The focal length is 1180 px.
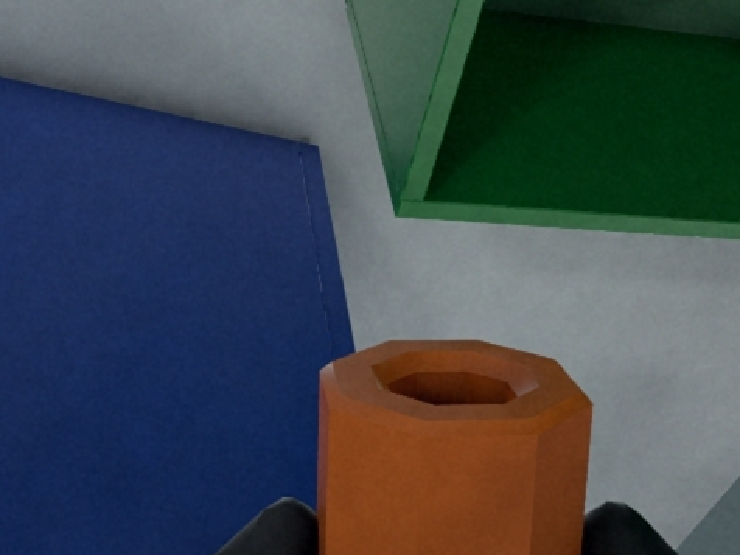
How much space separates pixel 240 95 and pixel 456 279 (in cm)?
8.1

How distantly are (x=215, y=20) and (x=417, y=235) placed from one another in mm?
78

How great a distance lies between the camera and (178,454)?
189 mm

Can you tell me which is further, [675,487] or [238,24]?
[675,487]

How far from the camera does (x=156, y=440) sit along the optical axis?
18.9 cm

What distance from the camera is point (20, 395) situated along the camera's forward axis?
186 millimetres

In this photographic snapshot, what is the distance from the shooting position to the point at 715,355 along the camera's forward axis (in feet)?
1.122

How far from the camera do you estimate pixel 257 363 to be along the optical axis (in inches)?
8.25

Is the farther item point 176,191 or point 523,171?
point 176,191

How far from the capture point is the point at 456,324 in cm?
31.6

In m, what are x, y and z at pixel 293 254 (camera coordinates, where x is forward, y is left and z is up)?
(0.235, 0.015, 0.005)

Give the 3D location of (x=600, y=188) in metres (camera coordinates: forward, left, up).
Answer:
(0.202, -0.040, 0.015)

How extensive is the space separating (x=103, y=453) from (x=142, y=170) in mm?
72

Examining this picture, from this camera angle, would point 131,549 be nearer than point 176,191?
Yes

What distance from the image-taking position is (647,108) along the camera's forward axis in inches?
8.87

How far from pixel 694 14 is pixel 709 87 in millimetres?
22

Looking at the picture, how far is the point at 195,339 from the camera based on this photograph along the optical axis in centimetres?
20.8
